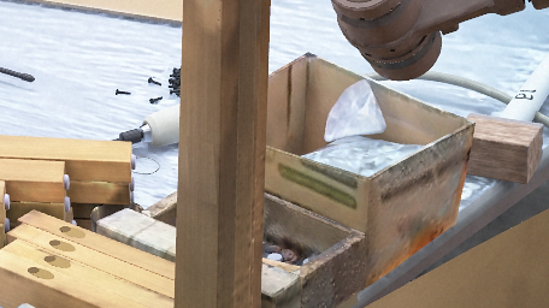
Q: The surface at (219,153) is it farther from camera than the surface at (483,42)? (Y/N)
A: N.
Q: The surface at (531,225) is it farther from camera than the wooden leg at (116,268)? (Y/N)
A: N.
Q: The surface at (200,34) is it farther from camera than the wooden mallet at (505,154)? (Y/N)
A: N.
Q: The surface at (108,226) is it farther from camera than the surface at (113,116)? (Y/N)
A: N.
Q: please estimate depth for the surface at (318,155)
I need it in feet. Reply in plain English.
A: The depth of the surface at (318,155) is 9.1ft.
